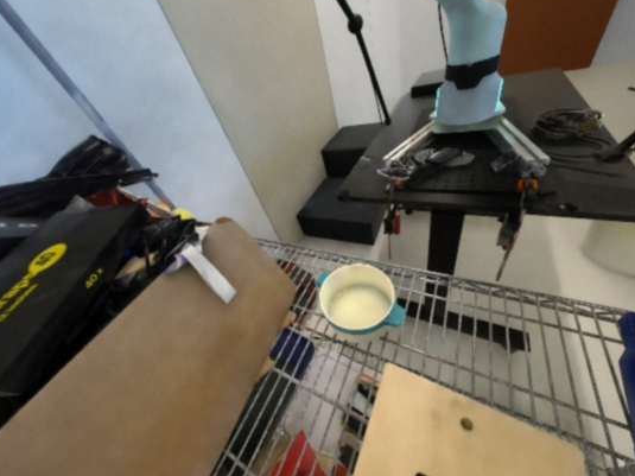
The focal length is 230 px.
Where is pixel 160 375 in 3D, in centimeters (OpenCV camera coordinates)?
(-19.8, 17.3, 29.2)

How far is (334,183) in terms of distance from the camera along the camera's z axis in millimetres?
1776

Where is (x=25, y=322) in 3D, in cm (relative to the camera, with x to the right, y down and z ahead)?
(-31.7, 9.0, 24.7)

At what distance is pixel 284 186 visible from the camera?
143.8 cm

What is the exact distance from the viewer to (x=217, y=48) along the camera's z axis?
3.031ft

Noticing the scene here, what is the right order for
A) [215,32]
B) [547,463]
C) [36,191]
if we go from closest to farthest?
[547,463] → [36,191] → [215,32]

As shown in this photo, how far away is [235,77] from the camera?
1018mm

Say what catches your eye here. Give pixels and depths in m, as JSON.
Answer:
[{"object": "black package", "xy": [77, 258], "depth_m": 0.305}]

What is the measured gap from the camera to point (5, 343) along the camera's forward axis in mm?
232

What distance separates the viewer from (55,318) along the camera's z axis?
0.836ft

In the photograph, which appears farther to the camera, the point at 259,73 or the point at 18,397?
the point at 259,73

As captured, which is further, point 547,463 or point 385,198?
point 385,198

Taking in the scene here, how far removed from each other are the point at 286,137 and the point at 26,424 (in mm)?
1420

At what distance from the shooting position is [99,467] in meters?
0.244

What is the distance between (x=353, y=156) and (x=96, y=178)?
1458 mm

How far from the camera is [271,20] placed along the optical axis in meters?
1.140

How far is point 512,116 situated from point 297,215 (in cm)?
118.5

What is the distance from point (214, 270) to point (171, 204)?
1.906 ft
